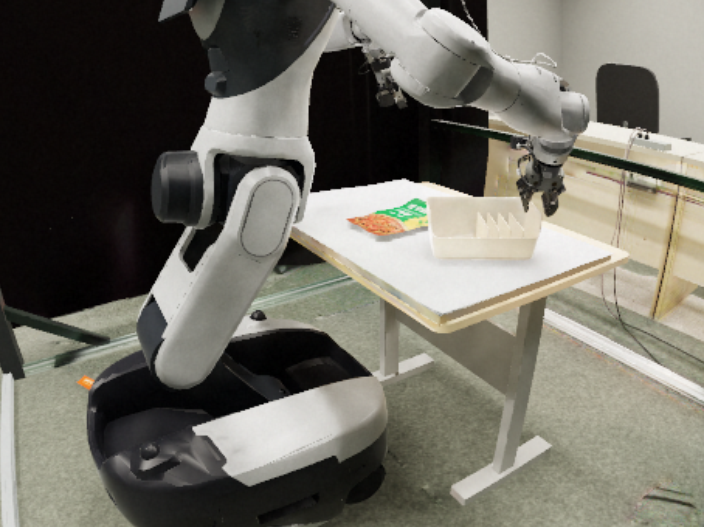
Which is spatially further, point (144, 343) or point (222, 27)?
point (144, 343)

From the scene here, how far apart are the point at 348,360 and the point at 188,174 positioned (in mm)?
718

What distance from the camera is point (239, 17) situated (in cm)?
82.9

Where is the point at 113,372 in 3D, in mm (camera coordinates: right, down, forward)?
(-605, 278, 1182)

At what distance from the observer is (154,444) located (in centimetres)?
90.3

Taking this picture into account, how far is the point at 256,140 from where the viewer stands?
36.88 inches

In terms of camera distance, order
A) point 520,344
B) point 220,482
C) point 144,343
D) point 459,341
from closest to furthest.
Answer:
point 220,482
point 144,343
point 520,344
point 459,341

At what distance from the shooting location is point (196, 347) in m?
1.003

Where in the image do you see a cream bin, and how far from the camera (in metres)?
(489, 219), 1.075 metres

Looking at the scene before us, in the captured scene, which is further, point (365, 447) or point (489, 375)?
point (489, 375)

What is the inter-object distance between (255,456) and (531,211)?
76.6 centimetres

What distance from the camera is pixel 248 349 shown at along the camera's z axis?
134.8cm

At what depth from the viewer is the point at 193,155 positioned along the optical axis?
96.5 centimetres

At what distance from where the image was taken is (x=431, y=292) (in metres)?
0.884

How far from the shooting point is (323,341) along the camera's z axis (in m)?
1.455

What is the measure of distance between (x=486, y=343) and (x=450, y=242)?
417mm

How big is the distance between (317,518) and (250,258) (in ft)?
2.030

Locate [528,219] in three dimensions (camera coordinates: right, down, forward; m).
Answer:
(0.384, -0.097, 1.066)
